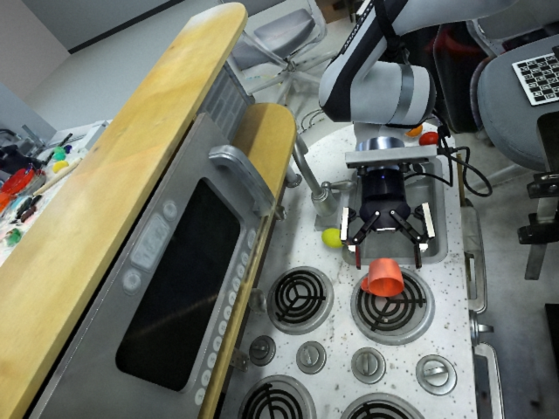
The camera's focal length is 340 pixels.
**Say which is nearer to the lens: the tap spout at pixel column 303, row 165 or point column 119, row 353.**
point column 119, row 353

**Compute the depth of point column 283, row 299 in camera coordinates.**
64.4cm

**How far is the orange cup at pixel column 383, row 273 from where the picture was taken?**
52.6cm

